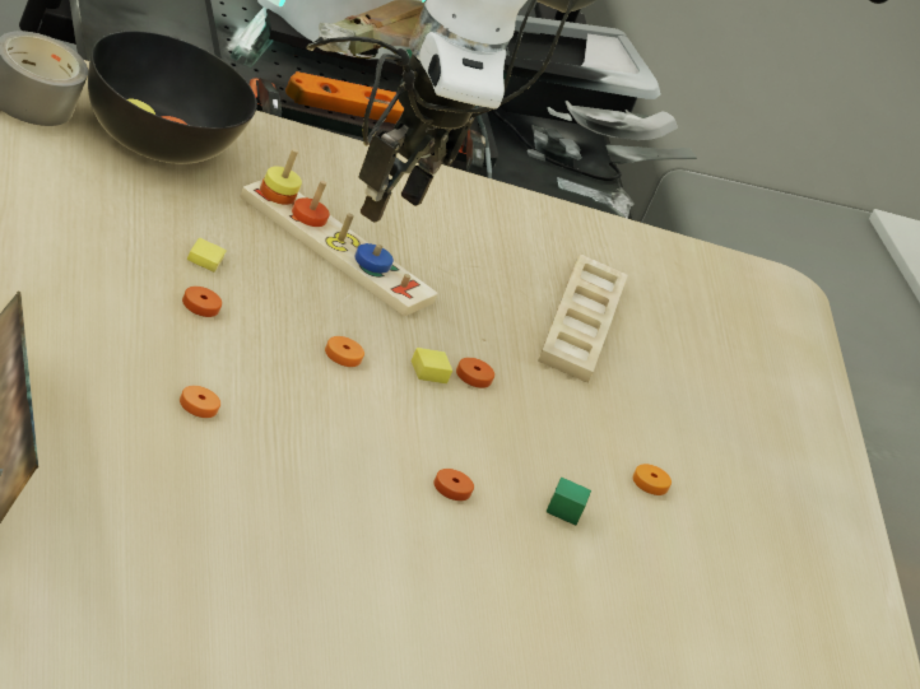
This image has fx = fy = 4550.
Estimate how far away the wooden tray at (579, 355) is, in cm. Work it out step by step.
Real size ≈ 5.6 cm
Edge pixels: (556, 308), (609, 328)
Size in the image = √((609 − 556)² + (328 − 308)²) = 57 px
Distance = focal length × real size ÷ size in the image = 4550 × 5.6 ÷ 57 = 447.0 cm
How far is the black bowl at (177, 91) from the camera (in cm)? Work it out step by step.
Real size ≈ 16.3 cm
Edge pixels: (89, 60), (239, 135)
Size in the image = √((239 − 89)² + (135 − 60)²) = 168 px
Distance = focal length × real size ÷ size in the image = 4550 × 16.3 ÷ 168 = 441.5 cm
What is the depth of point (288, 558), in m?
3.986
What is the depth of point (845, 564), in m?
4.340
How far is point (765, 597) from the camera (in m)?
4.235
